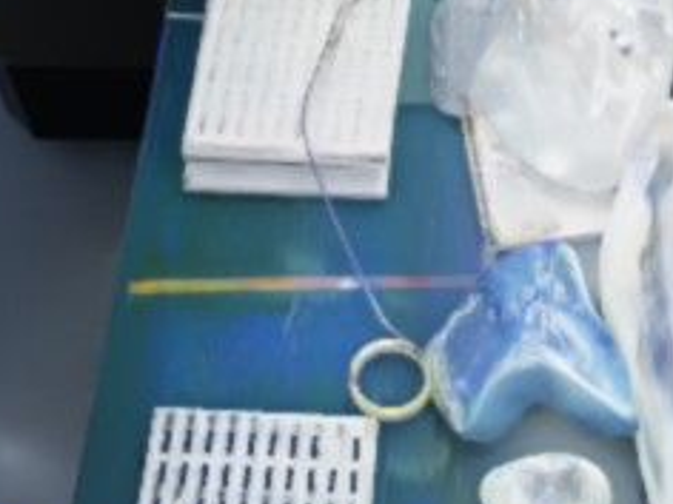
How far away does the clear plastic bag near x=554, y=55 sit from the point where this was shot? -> 5.3 ft
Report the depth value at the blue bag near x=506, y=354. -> 4.8 ft
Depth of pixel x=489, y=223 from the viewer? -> 5.3 ft
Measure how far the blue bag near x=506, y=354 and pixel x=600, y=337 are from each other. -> 0.3 ft
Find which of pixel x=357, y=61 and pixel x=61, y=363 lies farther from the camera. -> Pixel x=61, y=363
